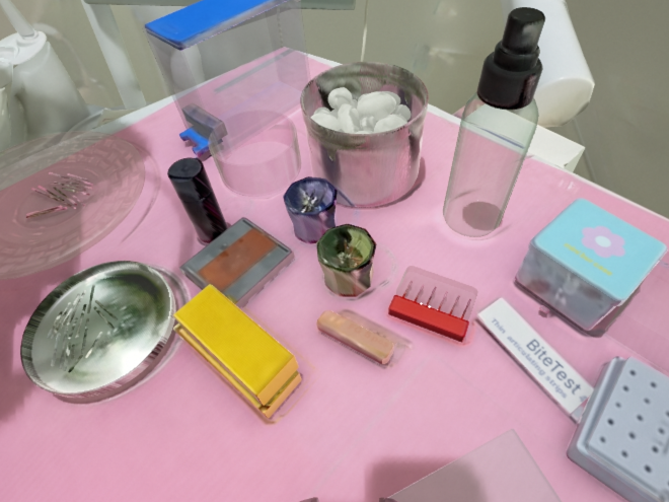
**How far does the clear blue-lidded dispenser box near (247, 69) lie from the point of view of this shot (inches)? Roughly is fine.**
11 inches

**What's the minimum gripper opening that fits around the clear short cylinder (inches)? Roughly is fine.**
2 inches

